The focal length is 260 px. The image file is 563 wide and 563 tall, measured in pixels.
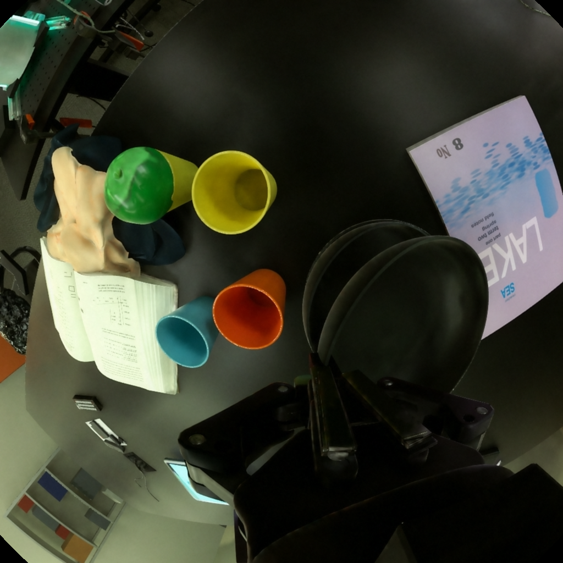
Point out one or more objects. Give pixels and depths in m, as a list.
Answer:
- green sphere [142, 191]: 0.200 m
- peach cloth [73, 244]: 0.290 m
- blue cup [193, 329]: 0.370 m
- orange cup [235, 312]: 0.313 m
- yellow cup [226, 178]: 0.274 m

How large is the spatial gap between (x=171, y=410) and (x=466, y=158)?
694 mm

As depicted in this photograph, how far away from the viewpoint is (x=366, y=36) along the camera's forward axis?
20.0cm

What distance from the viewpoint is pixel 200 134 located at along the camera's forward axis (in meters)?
0.285

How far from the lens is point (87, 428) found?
738 mm

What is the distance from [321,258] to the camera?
0.223 meters

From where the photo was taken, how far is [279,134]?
270 millimetres

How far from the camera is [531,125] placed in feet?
0.587

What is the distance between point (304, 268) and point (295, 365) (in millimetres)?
156

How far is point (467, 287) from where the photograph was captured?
0.193 metres

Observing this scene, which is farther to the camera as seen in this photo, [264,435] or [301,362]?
[301,362]

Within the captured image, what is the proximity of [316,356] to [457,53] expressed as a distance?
15.14 inches

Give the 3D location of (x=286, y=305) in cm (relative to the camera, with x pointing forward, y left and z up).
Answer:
(34.9, -0.6, -3.3)

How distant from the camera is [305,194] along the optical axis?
0.956ft

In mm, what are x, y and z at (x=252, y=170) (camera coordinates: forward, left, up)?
(288, 34, 131)

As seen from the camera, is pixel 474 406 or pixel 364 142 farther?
pixel 364 142

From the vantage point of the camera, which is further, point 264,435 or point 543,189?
point 543,189

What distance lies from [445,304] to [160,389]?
0.493 m
